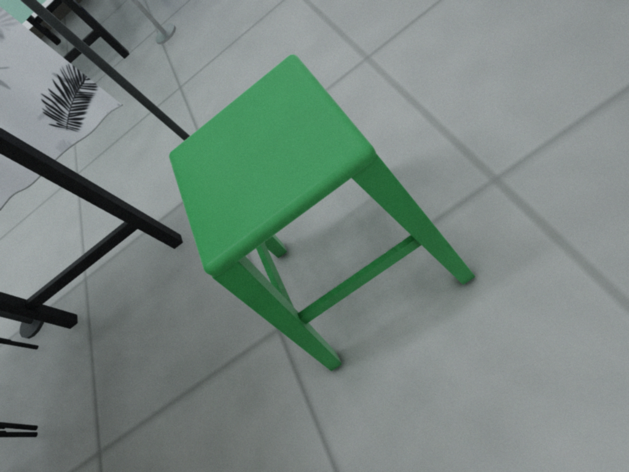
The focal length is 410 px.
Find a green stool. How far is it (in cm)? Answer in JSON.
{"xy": [295, 130], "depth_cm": 58.6}
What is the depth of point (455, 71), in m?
1.079
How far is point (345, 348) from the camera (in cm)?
89.5
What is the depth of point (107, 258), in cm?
143.4
